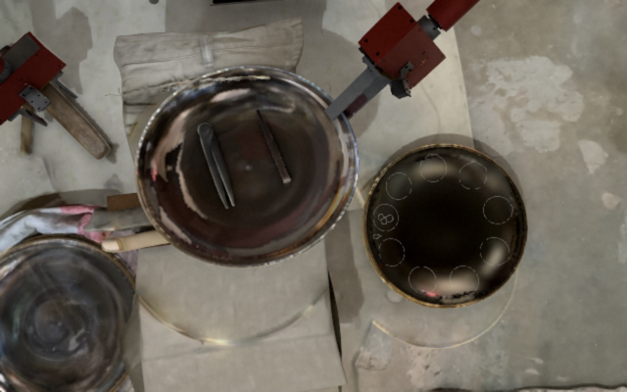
The plate at <298, 213> width? -> Approx. 32.5cm
Give me the depth of the plate at <298, 213>. -> Approx. 77.3cm
Find the real distance, not the image one, between the dark grey utensil at <213, 153> and the plate at <298, 213>. -> Approx. 16.0cm
